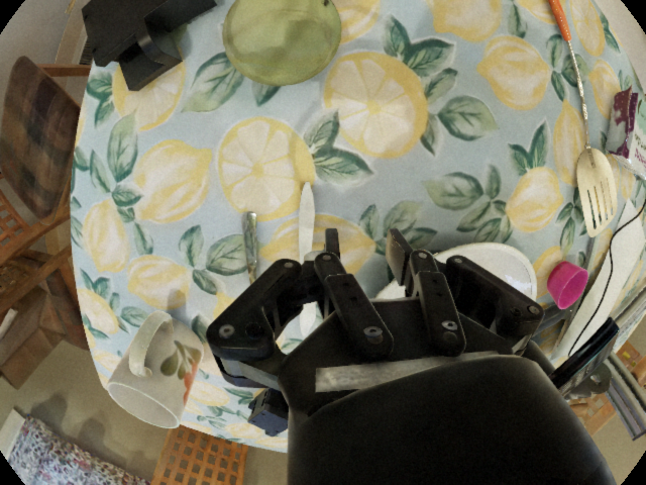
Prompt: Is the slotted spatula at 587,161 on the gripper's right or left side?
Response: right

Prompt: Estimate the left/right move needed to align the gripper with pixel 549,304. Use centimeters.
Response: 29.5 centimeters right

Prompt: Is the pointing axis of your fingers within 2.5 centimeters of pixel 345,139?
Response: no

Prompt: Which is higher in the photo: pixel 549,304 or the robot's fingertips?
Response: the robot's fingertips

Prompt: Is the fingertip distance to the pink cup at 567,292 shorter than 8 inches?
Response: no

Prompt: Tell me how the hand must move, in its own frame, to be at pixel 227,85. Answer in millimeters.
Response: 92 millimeters left; 107 millimeters up; 35 millimeters forward

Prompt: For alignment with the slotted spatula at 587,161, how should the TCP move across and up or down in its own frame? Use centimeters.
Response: 26.1 centimeters right; 7.8 centimeters up

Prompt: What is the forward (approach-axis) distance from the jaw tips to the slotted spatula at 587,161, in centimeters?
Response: 2.9 centimeters

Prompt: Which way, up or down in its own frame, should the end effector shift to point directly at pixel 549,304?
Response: down

